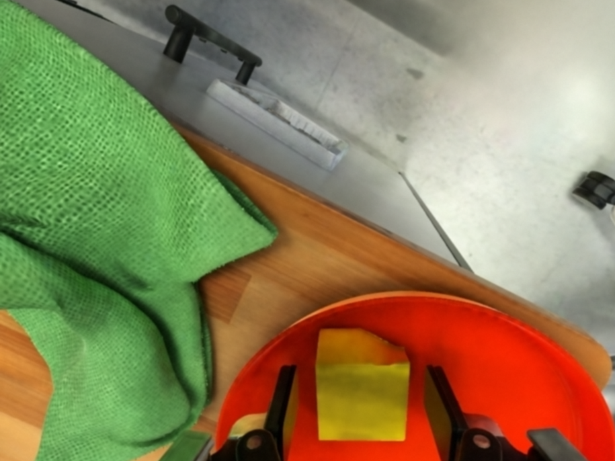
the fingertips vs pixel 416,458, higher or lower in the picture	higher
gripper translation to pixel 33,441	190 millimetres to the left, 64 millimetres down, 28 millimetres forward
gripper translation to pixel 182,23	136 millimetres to the left, 200 millimetres up, 159 millimetres forward
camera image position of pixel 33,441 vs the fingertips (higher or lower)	lower
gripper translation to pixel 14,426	199 millimetres to the left, 54 millimetres down, 28 millimetres forward
